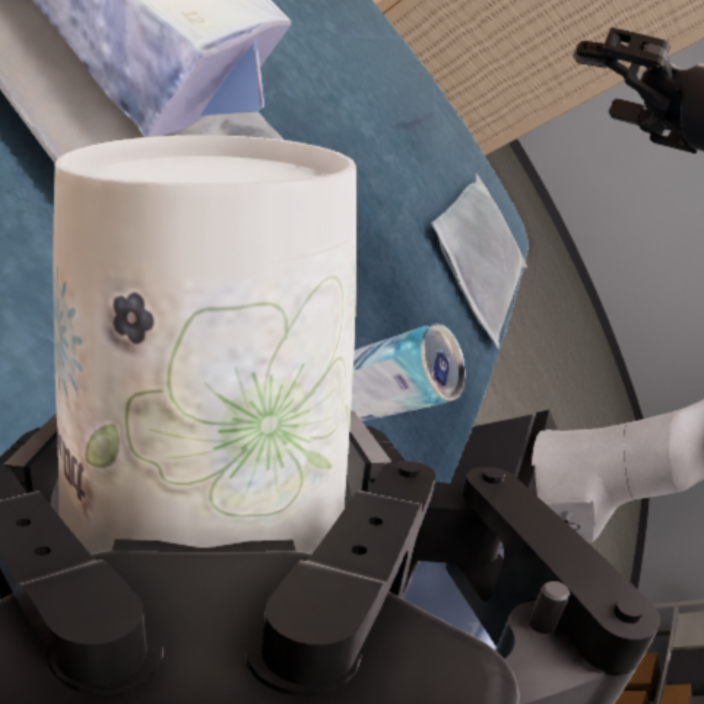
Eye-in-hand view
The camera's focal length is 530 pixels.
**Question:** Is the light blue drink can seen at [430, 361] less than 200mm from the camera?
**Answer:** nope

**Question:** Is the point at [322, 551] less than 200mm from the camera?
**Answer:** yep

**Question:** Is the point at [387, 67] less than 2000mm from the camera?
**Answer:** yep

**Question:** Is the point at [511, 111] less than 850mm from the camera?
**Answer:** nope

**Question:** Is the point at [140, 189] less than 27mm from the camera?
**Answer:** nope

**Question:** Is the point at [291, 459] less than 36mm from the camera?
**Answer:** nope

